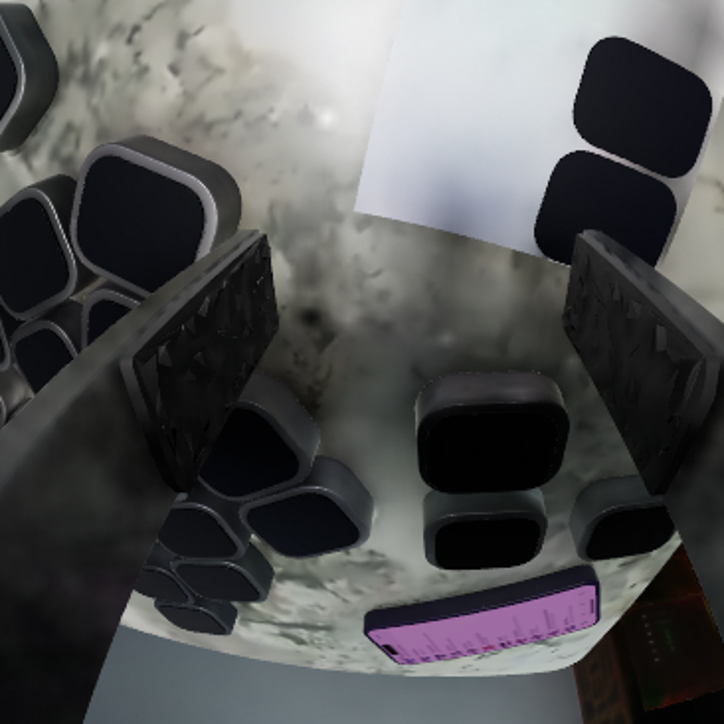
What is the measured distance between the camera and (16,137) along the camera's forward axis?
0.431ft

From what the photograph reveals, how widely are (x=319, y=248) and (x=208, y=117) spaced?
0.064m

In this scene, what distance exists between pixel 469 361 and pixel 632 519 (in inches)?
4.74

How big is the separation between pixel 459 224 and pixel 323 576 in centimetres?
23.2

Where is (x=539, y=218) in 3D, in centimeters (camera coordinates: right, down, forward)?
(5.9, -4.9, 13.7)

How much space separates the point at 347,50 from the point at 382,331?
103mm

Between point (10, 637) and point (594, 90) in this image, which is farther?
point (594, 90)

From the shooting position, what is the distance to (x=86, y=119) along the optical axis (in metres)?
0.136

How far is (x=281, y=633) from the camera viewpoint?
33.0 centimetres

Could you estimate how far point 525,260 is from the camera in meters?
0.149

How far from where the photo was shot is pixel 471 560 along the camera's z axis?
20.7 centimetres

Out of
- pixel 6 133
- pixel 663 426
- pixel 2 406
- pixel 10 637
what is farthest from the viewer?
pixel 2 406

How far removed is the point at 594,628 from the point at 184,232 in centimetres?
40.1

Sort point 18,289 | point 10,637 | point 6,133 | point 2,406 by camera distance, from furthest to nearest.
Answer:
point 2,406, point 18,289, point 6,133, point 10,637

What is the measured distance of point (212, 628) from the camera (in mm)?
295

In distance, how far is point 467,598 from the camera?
0.834 feet

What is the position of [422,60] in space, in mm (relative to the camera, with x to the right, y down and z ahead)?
(16, -93, 115)

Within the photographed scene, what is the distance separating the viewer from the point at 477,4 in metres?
0.103

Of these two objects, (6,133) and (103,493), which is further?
(6,133)

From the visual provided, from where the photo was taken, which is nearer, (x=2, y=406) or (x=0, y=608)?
(x=0, y=608)

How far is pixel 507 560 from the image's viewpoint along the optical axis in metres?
0.206

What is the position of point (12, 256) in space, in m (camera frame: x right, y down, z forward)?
(-0.149, -0.044, 0.146)

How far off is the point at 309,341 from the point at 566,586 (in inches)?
8.39
